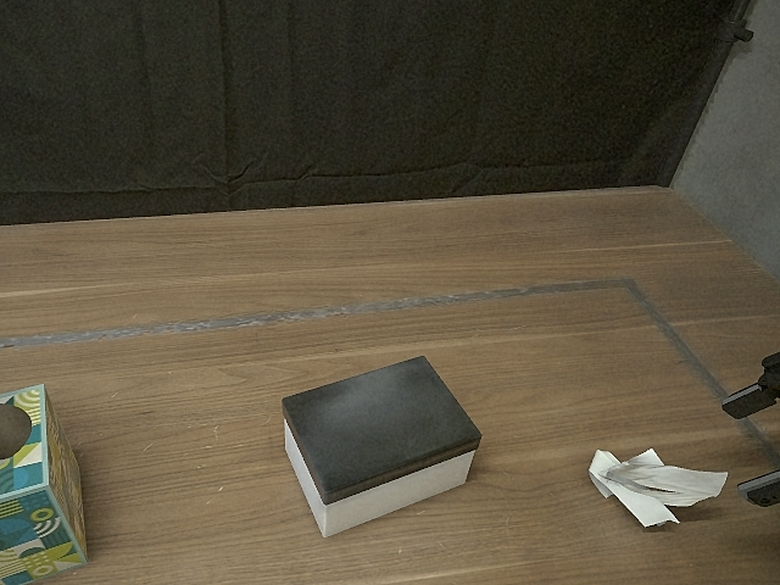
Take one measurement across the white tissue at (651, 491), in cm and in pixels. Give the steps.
Real span ~ 6.1 cm
Endpoints: (642, 522), (661, 461)
Apparent span = sqrt((661 - 642)**2 + (522 - 461)**2) = 64 px
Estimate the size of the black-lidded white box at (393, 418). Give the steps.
Real span ~ 16.5 cm
Endpoints: (301, 453), (454, 396)
Apparent span = sqrt((454 - 301)**2 + (453 - 396)**2) = 163 px
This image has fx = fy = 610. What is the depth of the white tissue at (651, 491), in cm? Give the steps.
Depth = focal length * real span / apparent span = 610 * 6.1 / 64 = 58.1 cm
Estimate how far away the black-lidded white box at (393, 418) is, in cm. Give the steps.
Depth = focal length * real span / apparent span = 610 * 16.5 / 163 = 61.7 cm
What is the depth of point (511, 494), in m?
0.617
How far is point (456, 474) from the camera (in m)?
0.604
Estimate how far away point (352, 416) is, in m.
0.585
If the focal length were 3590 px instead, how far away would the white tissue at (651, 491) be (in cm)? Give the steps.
Depth = focal length * real span / apparent span = 3590 * 6.1 / 64 = 342.2 cm
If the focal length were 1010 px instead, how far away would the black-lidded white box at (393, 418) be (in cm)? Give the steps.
Depth = focal length * real span / apparent span = 1010 * 16.5 / 163 = 102.2 cm
